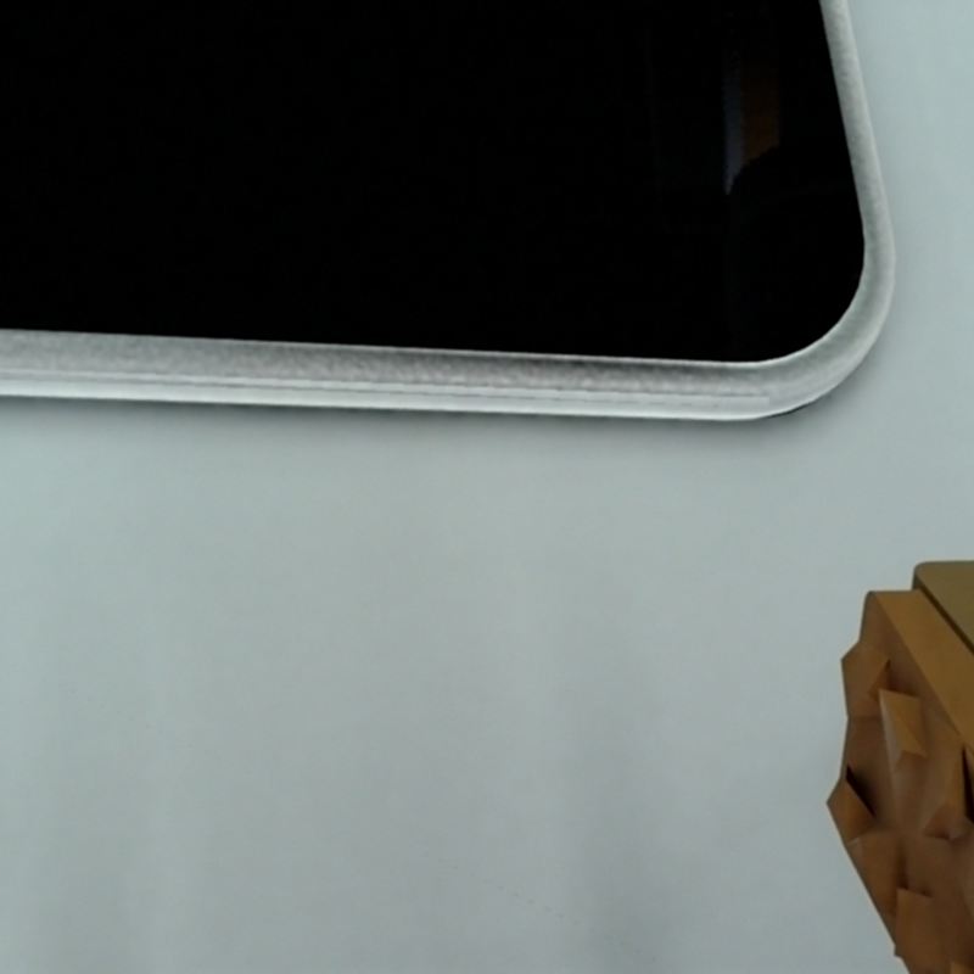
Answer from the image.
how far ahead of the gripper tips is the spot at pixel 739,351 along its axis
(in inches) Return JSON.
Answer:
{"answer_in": 3.5}
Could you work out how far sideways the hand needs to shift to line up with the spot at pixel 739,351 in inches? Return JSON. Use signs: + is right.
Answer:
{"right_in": 1.4}
